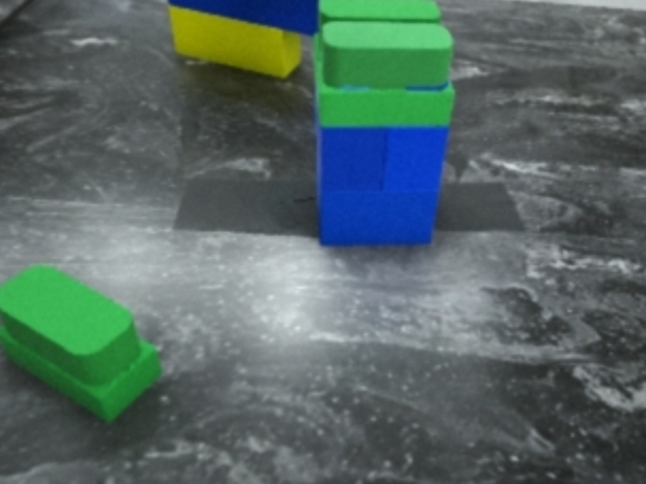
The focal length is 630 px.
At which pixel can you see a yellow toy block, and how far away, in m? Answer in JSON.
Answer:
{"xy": [245, 52], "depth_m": 0.500}

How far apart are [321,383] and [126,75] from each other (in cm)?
31.9

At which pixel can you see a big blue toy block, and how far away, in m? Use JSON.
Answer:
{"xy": [358, 209], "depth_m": 0.338}

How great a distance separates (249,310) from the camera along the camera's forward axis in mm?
318

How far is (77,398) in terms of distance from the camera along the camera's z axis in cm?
27.3

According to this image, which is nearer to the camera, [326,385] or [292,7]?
[326,385]

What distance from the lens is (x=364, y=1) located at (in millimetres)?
320

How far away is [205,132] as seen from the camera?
43.9 centimetres

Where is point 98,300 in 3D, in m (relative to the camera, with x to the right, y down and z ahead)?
(-0.092, 0.024, 0.270)

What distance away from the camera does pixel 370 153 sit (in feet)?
1.03

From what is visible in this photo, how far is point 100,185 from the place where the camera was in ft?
1.29

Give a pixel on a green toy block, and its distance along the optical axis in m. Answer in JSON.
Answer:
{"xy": [90, 336], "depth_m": 0.255}

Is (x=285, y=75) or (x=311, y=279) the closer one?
(x=311, y=279)

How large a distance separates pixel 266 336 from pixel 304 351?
0.068 ft

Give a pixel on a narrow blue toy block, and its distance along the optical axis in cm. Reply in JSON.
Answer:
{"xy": [404, 164], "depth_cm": 32.0}

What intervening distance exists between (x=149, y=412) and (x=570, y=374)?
191mm

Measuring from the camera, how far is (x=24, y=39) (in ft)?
1.76

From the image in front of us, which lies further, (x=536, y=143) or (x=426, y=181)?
(x=536, y=143)

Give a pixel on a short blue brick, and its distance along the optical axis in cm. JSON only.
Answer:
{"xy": [338, 170], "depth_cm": 32.1}

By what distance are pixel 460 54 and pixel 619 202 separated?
21.7 centimetres

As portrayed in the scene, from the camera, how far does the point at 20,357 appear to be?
285 mm

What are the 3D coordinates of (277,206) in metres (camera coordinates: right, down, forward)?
(-0.026, -0.020, 0.380)
